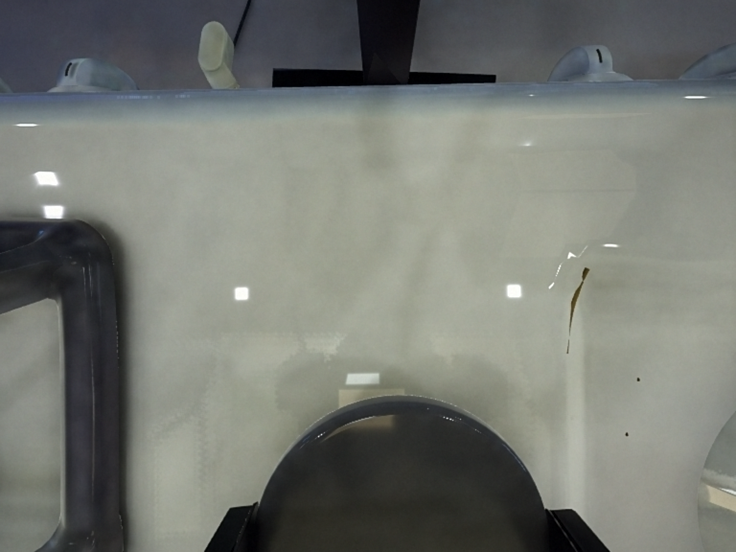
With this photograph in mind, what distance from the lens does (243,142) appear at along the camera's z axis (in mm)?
116

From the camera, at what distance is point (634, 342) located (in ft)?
0.423

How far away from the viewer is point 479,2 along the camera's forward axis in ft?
3.315

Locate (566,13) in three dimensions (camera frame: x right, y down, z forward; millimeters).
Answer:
(611, -805, 1002)

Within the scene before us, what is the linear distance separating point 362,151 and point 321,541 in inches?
4.49

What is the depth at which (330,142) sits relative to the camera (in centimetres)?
11.5

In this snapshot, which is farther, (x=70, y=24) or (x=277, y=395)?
(x=70, y=24)

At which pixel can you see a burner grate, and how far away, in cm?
(89, 522), 10.9 cm

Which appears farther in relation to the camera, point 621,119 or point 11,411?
point 11,411

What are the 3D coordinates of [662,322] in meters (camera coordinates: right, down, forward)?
(0.116, 0.018, 0.128)

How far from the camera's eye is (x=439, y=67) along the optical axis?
1015mm

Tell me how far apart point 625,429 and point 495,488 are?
3.53 inches

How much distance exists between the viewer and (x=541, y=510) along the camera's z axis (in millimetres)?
77

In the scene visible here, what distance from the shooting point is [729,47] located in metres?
0.161

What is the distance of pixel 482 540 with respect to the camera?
3.04 inches

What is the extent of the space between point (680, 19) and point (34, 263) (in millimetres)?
1583

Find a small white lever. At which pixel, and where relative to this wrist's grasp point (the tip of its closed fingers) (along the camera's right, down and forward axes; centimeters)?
(219, 66), offset (-10.5, -20.5, 12.1)

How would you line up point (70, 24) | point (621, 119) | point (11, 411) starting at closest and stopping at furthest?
point (621, 119)
point (11, 411)
point (70, 24)

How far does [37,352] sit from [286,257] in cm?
11.6
